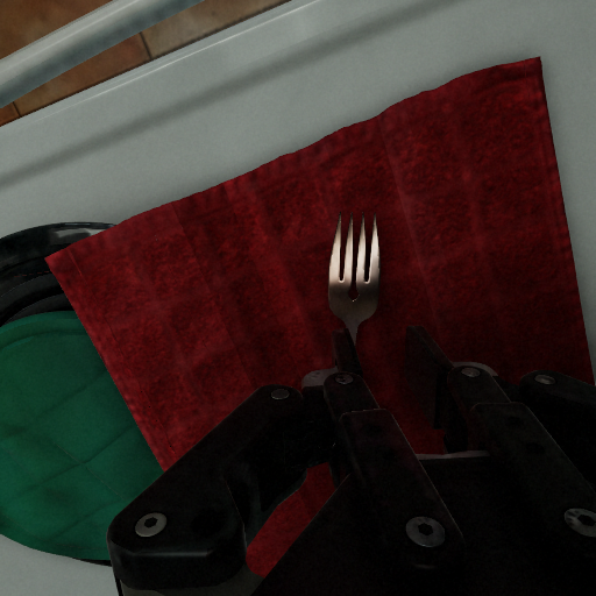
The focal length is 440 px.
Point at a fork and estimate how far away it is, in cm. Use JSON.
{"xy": [367, 305], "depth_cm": 22.6}
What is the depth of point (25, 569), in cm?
32.0
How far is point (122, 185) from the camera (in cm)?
23.1
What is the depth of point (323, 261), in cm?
23.5
